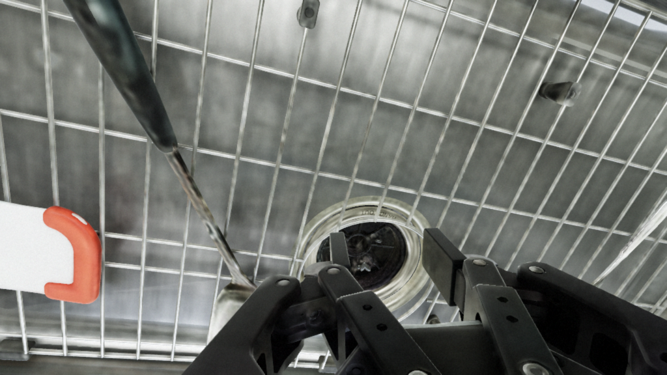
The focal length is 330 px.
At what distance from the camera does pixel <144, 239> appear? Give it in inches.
9.1 inches.
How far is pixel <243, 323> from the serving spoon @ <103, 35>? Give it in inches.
6.2 inches.
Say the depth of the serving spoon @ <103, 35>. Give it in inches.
6.4 inches.
